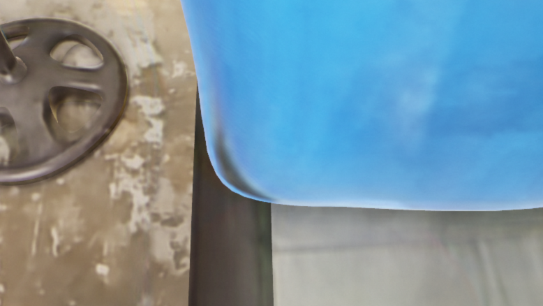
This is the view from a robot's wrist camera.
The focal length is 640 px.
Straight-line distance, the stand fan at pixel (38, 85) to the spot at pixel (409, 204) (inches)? Somewhere around 46.0in.
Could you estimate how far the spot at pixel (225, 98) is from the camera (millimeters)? It's 209mm away.
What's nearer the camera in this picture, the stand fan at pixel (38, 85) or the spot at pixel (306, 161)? The spot at pixel (306, 161), by the look of it.
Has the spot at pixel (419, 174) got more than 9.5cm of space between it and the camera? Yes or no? yes
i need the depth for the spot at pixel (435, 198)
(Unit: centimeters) I'd say 24.1cm.
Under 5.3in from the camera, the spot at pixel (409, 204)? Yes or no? no
